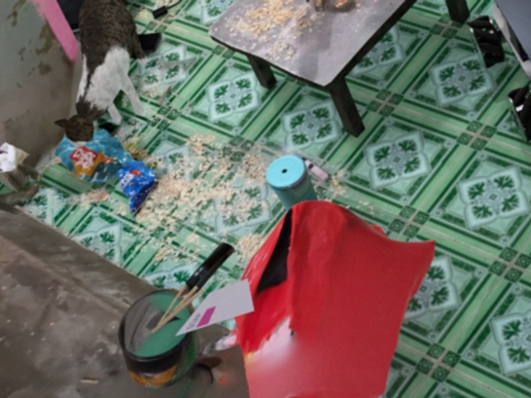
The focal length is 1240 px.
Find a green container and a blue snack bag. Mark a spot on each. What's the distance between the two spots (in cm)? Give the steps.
Green container: pixel (147, 318), depth ≈ 321.7 cm
Blue snack bag: pixel (142, 182), depth ≈ 373.5 cm
Gap across the image ≈ 39.8 cm
Depth gap = 373.5 − 321.7 = 51.8 cm
Total distance = √(gap across the image² + depth gap²) = √(39.8² + 51.8²) = 65.3 cm
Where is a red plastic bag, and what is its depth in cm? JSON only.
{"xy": [323, 327], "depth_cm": 295.9}
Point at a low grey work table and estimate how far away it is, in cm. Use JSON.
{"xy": [295, 52], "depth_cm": 343.6}
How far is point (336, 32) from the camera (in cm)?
342.2
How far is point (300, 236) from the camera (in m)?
3.091
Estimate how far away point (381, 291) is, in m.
3.005
